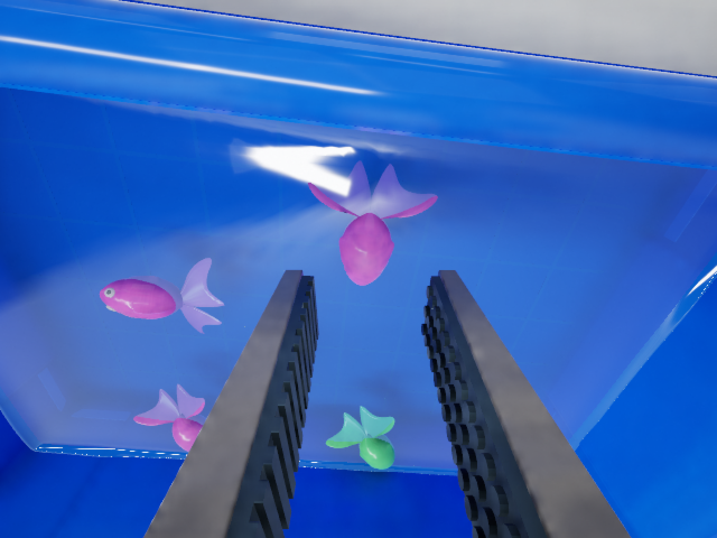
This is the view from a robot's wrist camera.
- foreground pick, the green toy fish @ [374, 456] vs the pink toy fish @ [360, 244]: The pink toy fish.
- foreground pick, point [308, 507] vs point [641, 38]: Point [641, 38].
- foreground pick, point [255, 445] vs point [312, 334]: Point [255, 445].
